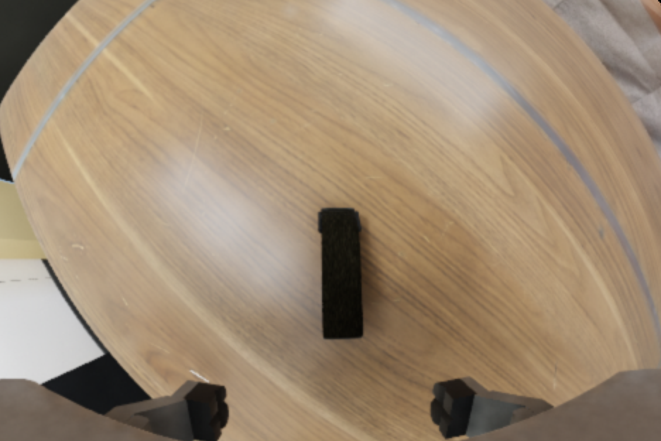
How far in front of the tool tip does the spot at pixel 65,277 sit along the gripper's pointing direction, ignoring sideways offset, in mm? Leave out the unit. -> 116
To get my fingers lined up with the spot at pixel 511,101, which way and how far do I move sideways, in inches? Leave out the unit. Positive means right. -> +7.7
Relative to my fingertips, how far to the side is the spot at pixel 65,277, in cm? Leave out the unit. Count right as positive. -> -27.2
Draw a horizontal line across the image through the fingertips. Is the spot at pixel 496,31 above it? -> yes
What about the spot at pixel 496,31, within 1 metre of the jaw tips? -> yes
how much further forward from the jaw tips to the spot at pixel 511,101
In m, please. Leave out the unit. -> 0.115
